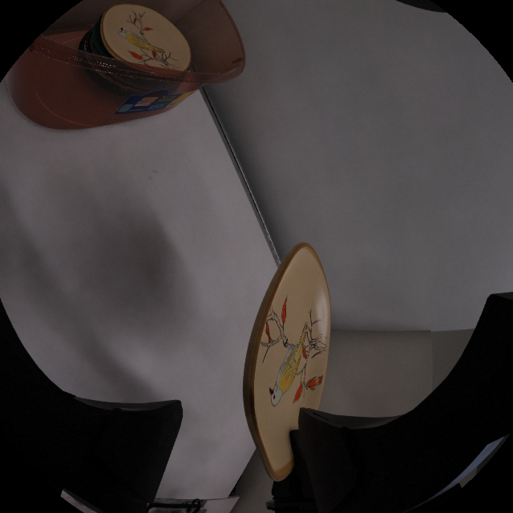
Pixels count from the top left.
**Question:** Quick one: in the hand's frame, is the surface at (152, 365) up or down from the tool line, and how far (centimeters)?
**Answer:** The up/down offset of the surface at (152, 365) from the tool axis, in the gripper's frame, is 13 centimeters down.

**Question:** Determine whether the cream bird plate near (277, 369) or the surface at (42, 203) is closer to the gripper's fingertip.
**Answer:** In the comparison of the cream bird plate near (277, 369) and the surface at (42, 203), the gripper's nearest is the cream bird plate near (277, 369).

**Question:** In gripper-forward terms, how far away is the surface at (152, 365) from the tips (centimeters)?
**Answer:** Projected onto the approach axis, the distance from the fingertips to the surface at (152, 365) comes to 17 centimeters.

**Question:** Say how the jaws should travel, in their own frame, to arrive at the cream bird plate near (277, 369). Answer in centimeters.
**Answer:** Measured from the fingertips in the gripper's own frame, the cream bird plate near (277, 369) lies 3 centimeters to the right, 2 centimeters down and 6 centimeters forward.

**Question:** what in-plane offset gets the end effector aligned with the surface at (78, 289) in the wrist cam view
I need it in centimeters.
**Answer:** To center the surface at (78, 289) on the tool axis, the gripper moves 22 centimeters to the left and 2 centimeters up.

